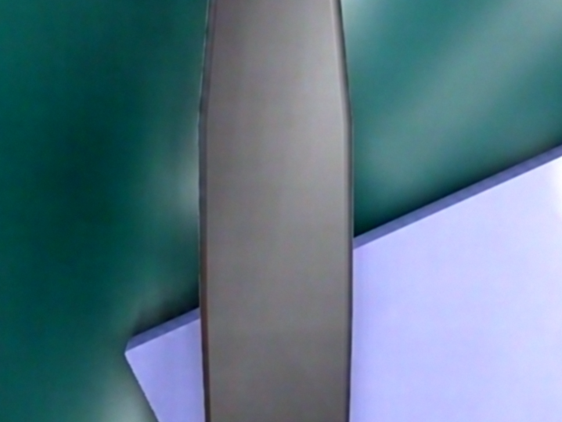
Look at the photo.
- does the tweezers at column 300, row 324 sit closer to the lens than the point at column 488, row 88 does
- yes
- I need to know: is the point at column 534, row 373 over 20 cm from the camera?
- no
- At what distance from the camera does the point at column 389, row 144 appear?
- 9.8 cm
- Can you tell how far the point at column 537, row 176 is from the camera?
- 9.4 cm
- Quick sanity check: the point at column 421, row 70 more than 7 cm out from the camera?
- yes
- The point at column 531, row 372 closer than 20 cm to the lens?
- yes
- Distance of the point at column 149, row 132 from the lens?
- 9.6 cm
